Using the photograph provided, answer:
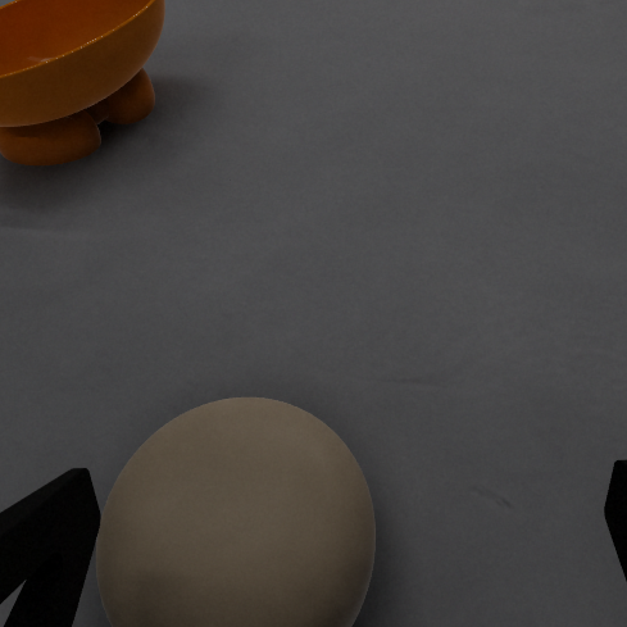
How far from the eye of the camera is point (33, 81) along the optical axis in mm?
238

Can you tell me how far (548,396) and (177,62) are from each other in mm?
290

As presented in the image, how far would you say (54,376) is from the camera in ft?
0.677

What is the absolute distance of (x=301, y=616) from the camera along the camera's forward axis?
0.124 meters

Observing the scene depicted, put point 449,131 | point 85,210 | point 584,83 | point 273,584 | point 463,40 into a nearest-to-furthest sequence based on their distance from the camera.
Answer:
point 273,584 → point 85,210 → point 449,131 → point 584,83 → point 463,40

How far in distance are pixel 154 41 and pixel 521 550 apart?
0.904 feet

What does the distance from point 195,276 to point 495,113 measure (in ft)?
0.592

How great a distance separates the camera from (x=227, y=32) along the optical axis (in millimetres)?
365

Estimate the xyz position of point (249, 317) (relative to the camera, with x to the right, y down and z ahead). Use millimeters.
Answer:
(-24, 1, 217)

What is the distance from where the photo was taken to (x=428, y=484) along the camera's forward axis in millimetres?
174

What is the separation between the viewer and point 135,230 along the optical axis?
251 mm

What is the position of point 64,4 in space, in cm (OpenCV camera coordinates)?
(-13.4, -16.7, 29.7)

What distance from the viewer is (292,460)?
0.460 feet

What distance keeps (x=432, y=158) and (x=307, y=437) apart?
0.175 m

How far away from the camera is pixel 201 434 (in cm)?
14.7

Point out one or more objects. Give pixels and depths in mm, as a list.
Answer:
- orange bowl [50,117]: 260 mm

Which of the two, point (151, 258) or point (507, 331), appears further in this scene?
point (151, 258)

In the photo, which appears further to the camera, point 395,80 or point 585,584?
point 395,80
